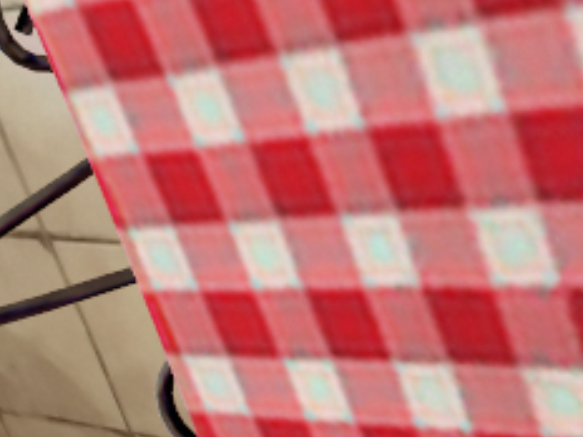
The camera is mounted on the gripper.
how far apart the spot at (187, 430) and the spot at (26, 53)
Give it in centimeters.
17.6
Estimate how far from the lens the spot at (26, 53) is. Give it in centimeters.
55.3
i need the depth for the spot at (23, 56)
Give it in centimeters.
55.3
What is the depth value of the spot at (41, 197) (centimeters)?
54.9
Depth to the spot at (187, 430), please. Give it in centimeters.
58.0
Estimate the camera's range to the spot at (116, 280). Give it in centimeters.
56.7
Could you tell me how far apart the spot at (116, 280) and the spot at (41, 197) really are (centimeters)?
4.9
